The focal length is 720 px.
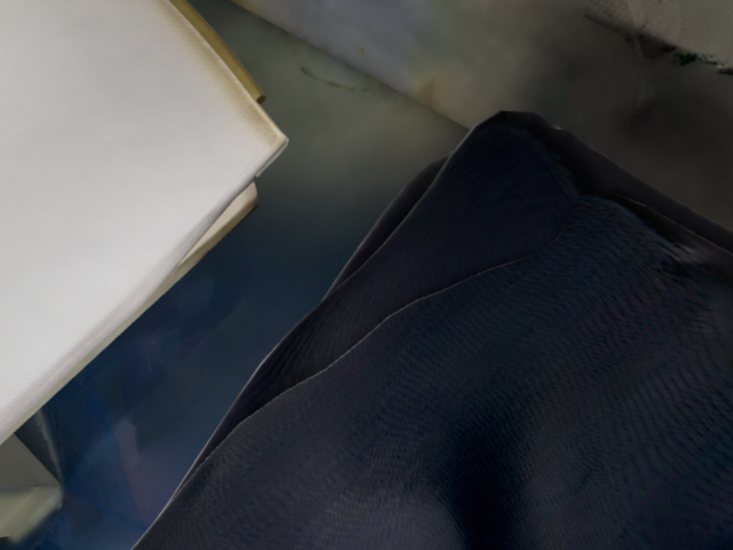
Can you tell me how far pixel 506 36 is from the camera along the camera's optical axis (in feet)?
3.566

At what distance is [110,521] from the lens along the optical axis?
114.8 cm

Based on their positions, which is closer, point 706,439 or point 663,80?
point 706,439

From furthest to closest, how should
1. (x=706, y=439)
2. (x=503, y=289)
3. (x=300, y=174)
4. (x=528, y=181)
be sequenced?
(x=300, y=174)
(x=528, y=181)
(x=503, y=289)
(x=706, y=439)

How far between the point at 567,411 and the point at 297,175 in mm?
987

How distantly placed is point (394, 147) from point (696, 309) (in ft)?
3.173

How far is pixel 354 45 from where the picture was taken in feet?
4.346

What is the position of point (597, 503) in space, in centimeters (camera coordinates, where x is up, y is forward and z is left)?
(-11.4, 36.2, -11.6)

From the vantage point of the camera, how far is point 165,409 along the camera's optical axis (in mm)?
1199

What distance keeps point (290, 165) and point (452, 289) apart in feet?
3.021

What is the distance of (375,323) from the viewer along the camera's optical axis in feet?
1.534

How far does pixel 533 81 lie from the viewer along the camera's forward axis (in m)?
1.148

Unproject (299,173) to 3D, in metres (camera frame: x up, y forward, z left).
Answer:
(0.186, 1.326, 0.123)

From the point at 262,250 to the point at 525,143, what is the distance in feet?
2.745

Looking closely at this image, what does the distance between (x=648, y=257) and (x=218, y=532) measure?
1.001 ft

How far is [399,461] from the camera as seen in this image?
1.355ft

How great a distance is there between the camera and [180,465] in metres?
1.176

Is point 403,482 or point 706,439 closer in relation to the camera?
point 706,439

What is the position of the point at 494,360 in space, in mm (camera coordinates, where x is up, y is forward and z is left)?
(-50, 427, -76)

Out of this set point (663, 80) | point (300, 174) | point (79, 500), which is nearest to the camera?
point (663, 80)

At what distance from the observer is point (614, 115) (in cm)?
111.6

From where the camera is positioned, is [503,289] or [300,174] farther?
[300,174]

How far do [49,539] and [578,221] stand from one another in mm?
1023
